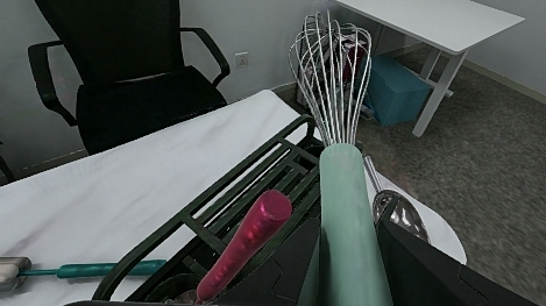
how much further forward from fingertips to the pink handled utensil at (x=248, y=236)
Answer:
70 mm.
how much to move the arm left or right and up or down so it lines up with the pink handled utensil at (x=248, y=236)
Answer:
55 mm to the left and 46 mm down.
